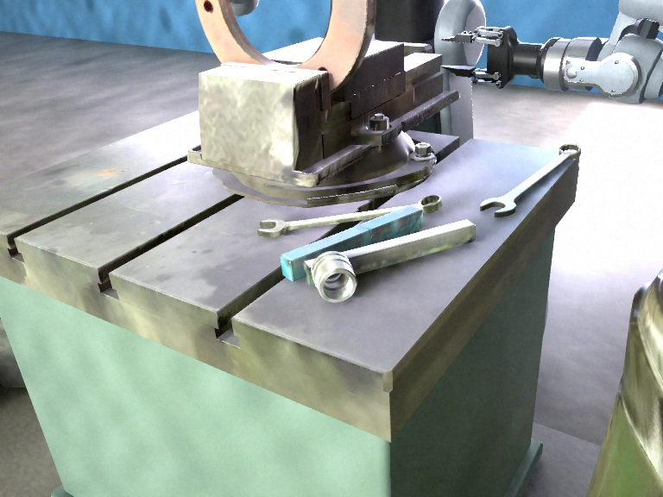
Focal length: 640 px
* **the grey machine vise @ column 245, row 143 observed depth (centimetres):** 78.0
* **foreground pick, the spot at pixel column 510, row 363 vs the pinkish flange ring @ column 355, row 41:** pinkish flange ring @ column 355, row 41
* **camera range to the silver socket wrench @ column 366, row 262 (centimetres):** 63.8
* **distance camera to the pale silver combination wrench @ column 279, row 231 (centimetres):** 73.0
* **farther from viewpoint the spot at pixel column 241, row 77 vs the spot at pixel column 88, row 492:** spot at pixel column 88, row 492
